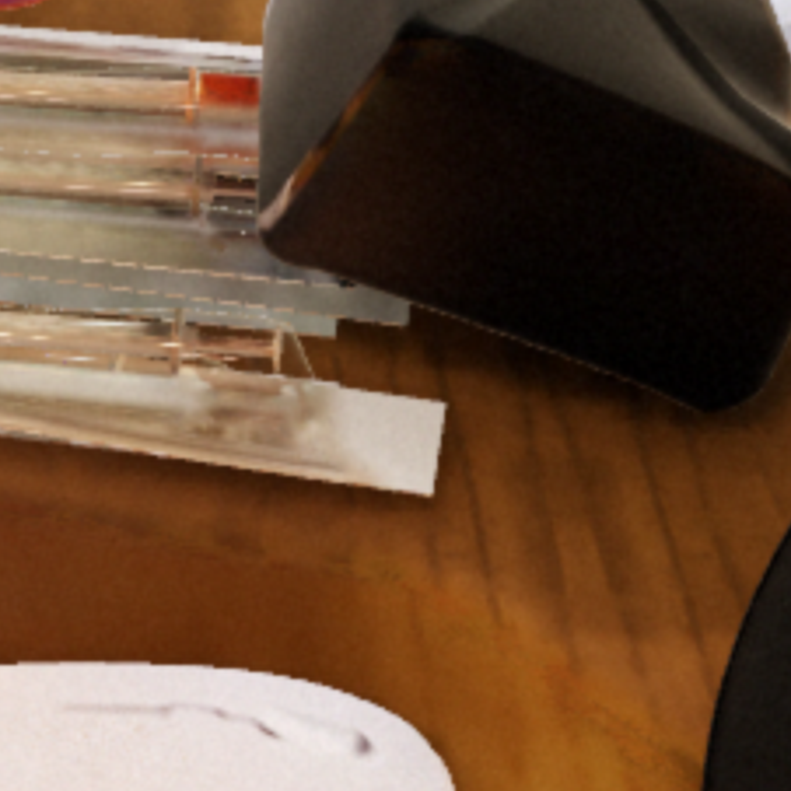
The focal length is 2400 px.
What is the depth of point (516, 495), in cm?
45.6
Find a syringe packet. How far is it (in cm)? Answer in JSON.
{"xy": [124, 390], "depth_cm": 45.9}
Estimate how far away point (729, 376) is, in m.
0.459
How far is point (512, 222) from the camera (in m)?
0.442
